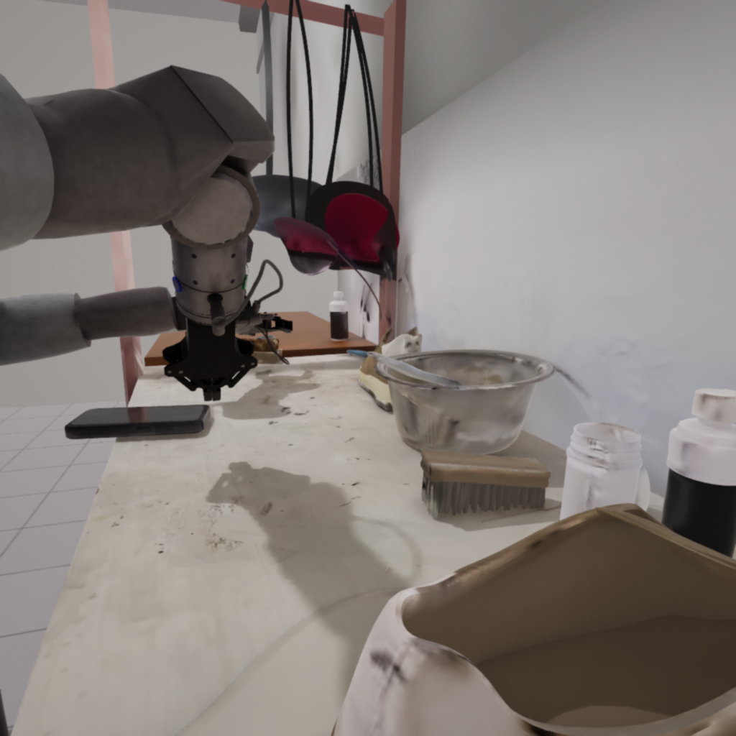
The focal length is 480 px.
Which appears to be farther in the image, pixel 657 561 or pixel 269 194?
pixel 269 194

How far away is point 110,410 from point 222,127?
502 millimetres

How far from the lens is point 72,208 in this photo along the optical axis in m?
0.21

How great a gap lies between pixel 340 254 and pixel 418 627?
2.964 ft

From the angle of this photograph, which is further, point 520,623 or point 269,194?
point 269,194

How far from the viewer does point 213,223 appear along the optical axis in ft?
1.08

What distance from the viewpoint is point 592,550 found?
204 millimetres

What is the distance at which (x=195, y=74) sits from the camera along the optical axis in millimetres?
283

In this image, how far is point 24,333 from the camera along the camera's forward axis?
60.4 cm

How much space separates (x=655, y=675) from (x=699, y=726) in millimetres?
74

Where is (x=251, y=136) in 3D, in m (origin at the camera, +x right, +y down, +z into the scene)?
(-0.072, -0.143, 0.298)

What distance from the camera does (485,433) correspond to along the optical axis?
52.9cm

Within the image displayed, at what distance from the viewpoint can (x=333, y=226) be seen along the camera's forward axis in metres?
0.99

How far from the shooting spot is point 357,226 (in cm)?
99.4

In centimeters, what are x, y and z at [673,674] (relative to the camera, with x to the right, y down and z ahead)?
(12.3, 12.3, 19.4)

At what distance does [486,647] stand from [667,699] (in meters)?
0.07
